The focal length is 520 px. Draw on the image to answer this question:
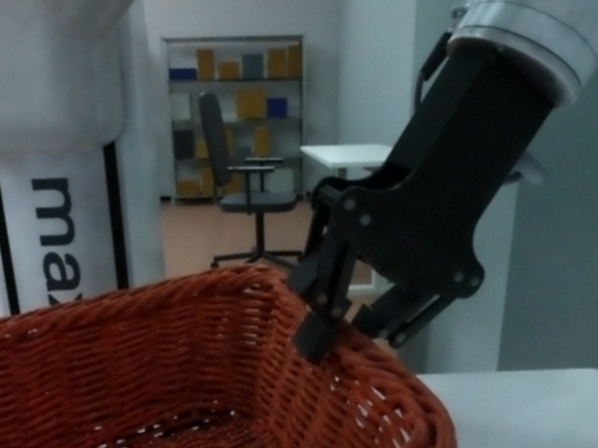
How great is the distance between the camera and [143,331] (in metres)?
0.297

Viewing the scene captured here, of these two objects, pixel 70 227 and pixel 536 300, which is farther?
pixel 536 300

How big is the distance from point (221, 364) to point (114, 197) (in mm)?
430

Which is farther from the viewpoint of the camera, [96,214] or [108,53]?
[96,214]

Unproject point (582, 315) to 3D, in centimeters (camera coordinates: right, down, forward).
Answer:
(53.0, 17.6, 102.2)

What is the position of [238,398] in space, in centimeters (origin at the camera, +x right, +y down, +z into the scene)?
(-3.7, 10.5, 30.6)

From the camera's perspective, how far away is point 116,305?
0.947ft

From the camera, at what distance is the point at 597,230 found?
0.990 metres

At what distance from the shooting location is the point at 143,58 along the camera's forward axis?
0.761 m

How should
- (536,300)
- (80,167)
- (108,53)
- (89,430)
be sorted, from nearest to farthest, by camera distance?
(89,430)
(108,53)
(80,167)
(536,300)

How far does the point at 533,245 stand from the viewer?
0.981 m

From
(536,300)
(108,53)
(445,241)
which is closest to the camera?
(445,241)

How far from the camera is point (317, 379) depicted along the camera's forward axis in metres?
0.251

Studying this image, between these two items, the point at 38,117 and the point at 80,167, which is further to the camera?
the point at 80,167

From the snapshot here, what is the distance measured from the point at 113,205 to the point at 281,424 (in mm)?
489

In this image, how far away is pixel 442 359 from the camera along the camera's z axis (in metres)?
1.323

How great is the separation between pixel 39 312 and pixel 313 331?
15.8 centimetres

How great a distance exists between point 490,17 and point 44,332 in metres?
0.264

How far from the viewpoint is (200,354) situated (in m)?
0.312

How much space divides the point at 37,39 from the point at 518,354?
3.127 ft

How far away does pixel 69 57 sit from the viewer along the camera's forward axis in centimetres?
48.5

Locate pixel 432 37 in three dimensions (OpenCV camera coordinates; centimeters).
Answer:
(33.5, -47.3, 141.3)

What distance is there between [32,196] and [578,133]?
87.5cm
